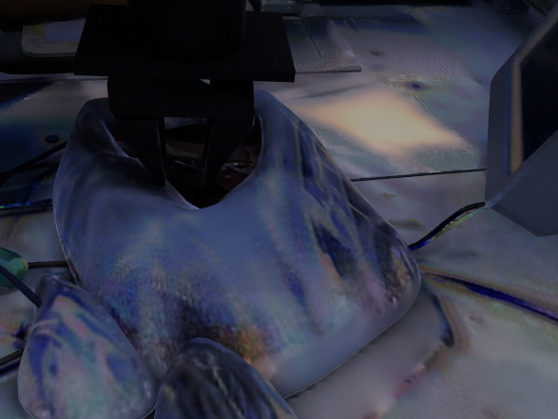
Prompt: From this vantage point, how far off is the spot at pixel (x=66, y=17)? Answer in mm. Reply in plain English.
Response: In camera coordinates, the spot at pixel (x=66, y=17) has a depth of 572 mm.

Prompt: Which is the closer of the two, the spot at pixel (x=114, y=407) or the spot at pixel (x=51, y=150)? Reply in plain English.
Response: Looking at the spot at pixel (x=114, y=407) and the spot at pixel (x=51, y=150), what sits nearer the lens is the spot at pixel (x=114, y=407).

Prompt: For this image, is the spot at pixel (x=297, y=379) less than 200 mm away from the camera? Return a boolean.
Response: False

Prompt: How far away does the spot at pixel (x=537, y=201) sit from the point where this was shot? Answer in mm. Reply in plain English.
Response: Judging by eye, the spot at pixel (x=537, y=201) is 285 mm from the camera.

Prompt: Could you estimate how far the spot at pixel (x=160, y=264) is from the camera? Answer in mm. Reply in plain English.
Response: The distance between the lens and the spot at pixel (x=160, y=264) is 302 mm.

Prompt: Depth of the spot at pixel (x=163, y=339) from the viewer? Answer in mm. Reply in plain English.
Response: The distance from the camera to the spot at pixel (x=163, y=339) is 291 mm.

